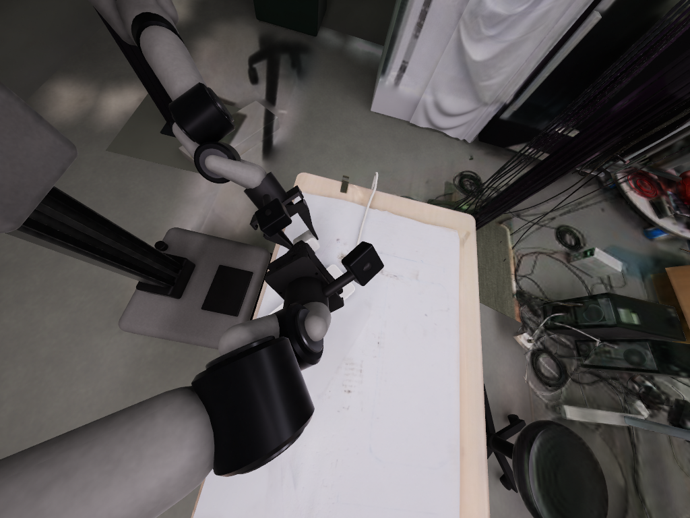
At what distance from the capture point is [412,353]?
548 mm

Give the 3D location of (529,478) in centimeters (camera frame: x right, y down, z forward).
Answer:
(57.2, 68.1, 69.9)

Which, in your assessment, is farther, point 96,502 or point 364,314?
point 364,314

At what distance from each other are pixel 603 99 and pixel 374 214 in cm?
85.9

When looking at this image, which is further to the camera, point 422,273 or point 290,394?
point 422,273

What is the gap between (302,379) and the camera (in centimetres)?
15.4

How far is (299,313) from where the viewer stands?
19.9 centimetres

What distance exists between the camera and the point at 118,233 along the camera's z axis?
58.9cm

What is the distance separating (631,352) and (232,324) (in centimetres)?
192.9

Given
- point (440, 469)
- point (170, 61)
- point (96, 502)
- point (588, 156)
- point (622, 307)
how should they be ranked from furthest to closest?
1. point (622, 307)
2. point (588, 156)
3. point (440, 469)
4. point (170, 61)
5. point (96, 502)

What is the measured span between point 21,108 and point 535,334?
79.20 inches

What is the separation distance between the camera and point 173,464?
0.352 feet

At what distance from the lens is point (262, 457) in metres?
0.12

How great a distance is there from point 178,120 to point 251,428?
0.37 metres

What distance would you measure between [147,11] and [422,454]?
91.0 centimetres

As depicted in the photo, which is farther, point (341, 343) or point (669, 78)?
point (669, 78)

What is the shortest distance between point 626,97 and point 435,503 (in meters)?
1.24

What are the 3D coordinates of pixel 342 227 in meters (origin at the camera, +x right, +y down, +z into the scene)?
(-0.007, -0.088, 0.632)

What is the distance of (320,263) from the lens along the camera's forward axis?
314 millimetres

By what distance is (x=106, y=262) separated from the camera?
0.59m

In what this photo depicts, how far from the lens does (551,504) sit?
68.0 cm

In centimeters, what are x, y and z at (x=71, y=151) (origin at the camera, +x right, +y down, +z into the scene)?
(-42.7, -16.8, 35.2)

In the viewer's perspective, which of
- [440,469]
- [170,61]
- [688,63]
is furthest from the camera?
[688,63]
